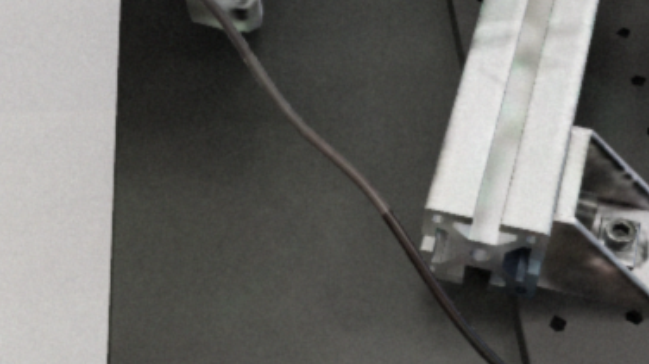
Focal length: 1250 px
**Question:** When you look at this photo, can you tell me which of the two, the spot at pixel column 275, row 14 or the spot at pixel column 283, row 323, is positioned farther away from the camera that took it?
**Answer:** spot at pixel column 275, row 14

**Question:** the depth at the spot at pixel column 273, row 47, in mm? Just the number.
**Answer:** 507

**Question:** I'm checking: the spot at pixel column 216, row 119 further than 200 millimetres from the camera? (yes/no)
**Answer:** Yes

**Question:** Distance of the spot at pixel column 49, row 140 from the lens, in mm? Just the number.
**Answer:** 1447

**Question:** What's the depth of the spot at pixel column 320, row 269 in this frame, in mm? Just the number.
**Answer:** 444

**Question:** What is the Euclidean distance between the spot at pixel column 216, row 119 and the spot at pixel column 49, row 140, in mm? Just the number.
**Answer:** 1003

